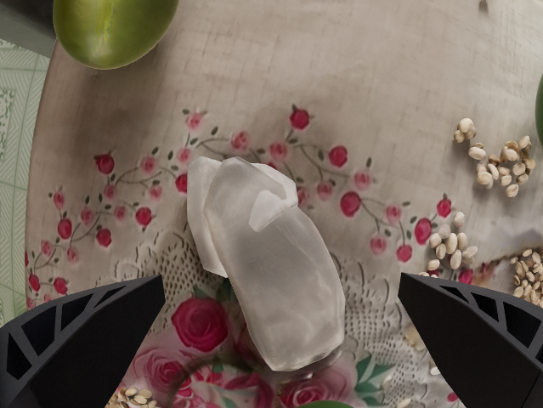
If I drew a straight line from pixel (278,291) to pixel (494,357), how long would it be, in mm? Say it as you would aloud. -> One hundred millimetres
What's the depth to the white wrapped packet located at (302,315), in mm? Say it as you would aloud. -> One hundred fifty-one millimetres
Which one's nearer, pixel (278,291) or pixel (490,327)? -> Pixel (490,327)
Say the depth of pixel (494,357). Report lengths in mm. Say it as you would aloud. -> Fifty-nine millimetres
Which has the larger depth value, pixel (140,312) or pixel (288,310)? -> Pixel (288,310)
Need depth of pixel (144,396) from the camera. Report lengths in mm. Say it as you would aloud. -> One hundred seventy-nine millimetres
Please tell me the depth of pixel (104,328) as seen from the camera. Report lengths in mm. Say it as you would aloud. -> Seventy-four millimetres
